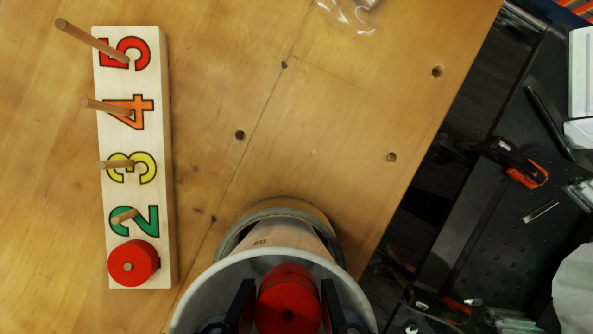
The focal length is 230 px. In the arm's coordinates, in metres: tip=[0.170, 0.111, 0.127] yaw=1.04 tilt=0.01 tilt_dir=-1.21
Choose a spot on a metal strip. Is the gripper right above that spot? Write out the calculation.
Metal strip: pixel (550, 205)
Spot straight below the gripper: (291, 249)
Gap right in the picture ~ 0.355 m
Gap up in the picture ~ 0.006 m
Picture right, in the arm's axes = (cos(yaw), sin(yaw)) = (cos(1.04), sin(1.04)) = (0.506, 0.862)
Picture up, in the arm's axes = (-sin(yaw), cos(yaw)) = (-0.862, 0.506)
Move = gap right * picture right + gap up * picture up = 0.355 * (0.506, 0.862) + 0.006 * (-0.862, 0.506) = (0.174, 0.309) m
Target = tip + move = (0.170, 0.111) + (0.174, 0.309) = (0.344, 0.420) m
Length of the move = sqrt(0.174**2 + 0.309**2) = 0.355 m
Lined up (within 0.02 m)? 0.355 >= 0.02, so no
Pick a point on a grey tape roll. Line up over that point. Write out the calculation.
Grey tape roll: pixel (278, 206)
Spot straight below the gripper: (291, 249)
Gap right in the picture ~ -0.008 m
Gap up in the picture ~ 0.046 m
Picture right, in the arm's axes = (cos(yaw), sin(yaw)) = (cos(1.04), sin(1.04)) = (0.506, 0.862)
Picture up, in the arm's axes = (-sin(yaw), cos(yaw)) = (-0.862, 0.506)
Move = gap right * picture right + gap up * picture up = -0.008 * (0.506, 0.862) + 0.046 * (-0.862, 0.506) = (-0.044, 0.016) m
Target = tip + move = (0.170, 0.111) + (-0.044, 0.016) = (0.126, 0.127) m
Length of the move = sqrt((-0.044)**2 + 0.016**2) = 0.047 m
Lined up to begin with (within 0.02 m)? 0.047 >= 0.02, so no
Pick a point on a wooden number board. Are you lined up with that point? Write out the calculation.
Wooden number board: pixel (121, 76)
Spot straight below the gripper: (291, 249)
Gap right in the picture ~ -0.135 m
Gap up in the picture ~ 0.143 m
Picture right, in the arm's axes = (cos(yaw), sin(yaw)) = (cos(1.04), sin(1.04)) = (0.506, 0.862)
Picture up, in the arm's axes = (-sin(yaw), cos(yaw)) = (-0.862, 0.506)
Move = gap right * picture right + gap up * picture up = -0.135 * (0.506, 0.862) + 0.143 * (-0.862, 0.506) = (-0.192, -0.044) m
Target = tip + move = (0.170, 0.111) + (-0.192, -0.044) = (-0.022, 0.067) m
Length of the move = sqrt((-0.192)**2 + (-0.044)**2) = 0.197 m
Lined up (within 0.02 m)? 0.197 >= 0.02, so no
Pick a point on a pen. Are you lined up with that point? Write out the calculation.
Pen: pixel (545, 117)
Spot straight below the gripper: (291, 249)
Gap right in the picture ~ 0.345 m
Gap up in the picture ~ 0.127 m
Picture right, in the arm's axes = (cos(yaw), sin(yaw)) = (cos(1.04), sin(1.04)) = (0.506, 0.862)
Picture up, in the arm's axes = (-sin(yaw), cos(yaw)) = (-0.862, 0.506)
Move = gap right * picture right + gap up * picture up = 0.345 * (0.506, 0.862) + 0.127 * (-0.862, 0.506) = (0.065, 0.362) m
Target = tip + move = (0.170, 0.111) + (0.065, 0.362) = (0.235, 0.473) m
Length of the move = sqrt(0.065**2 + 0.362**2) = 0.368 m
Lined up (within 0.02 m)? 0.368 >= 0.02, so no
